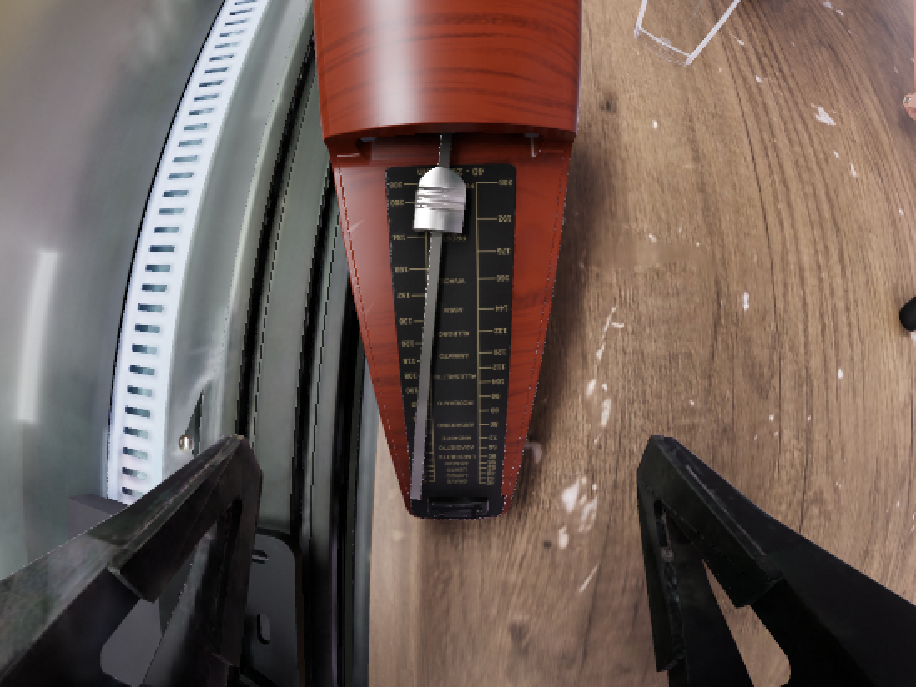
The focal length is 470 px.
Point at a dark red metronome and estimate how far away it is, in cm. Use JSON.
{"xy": [411, 69], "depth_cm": 12.3}
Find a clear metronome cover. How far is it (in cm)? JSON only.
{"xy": [666, 9], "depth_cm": 24.9}
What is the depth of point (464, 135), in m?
0.145
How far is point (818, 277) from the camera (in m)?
0.213
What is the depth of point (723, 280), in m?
0.212
